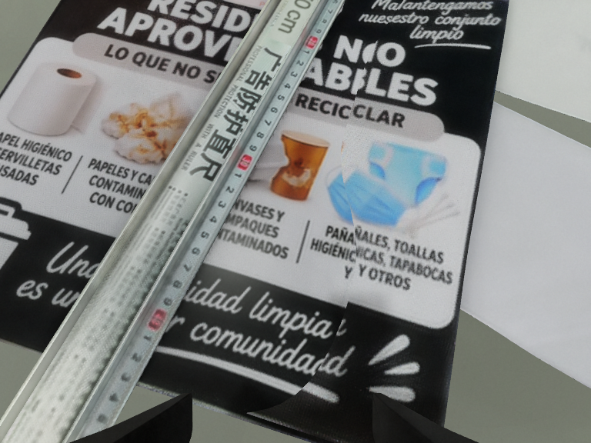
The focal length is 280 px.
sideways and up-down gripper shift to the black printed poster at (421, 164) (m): right: 0.083, then up: 0.096
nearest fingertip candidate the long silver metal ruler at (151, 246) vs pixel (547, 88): long silver metal ruler at (151, 246)
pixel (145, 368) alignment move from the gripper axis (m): left: 0.073, then down: 0.013
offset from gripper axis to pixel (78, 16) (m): left: 0.151, then up: 0.207
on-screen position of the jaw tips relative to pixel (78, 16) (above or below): below
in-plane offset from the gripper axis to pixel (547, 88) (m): right: 0.173, then up: 0.149
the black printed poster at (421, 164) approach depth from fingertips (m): 0.084
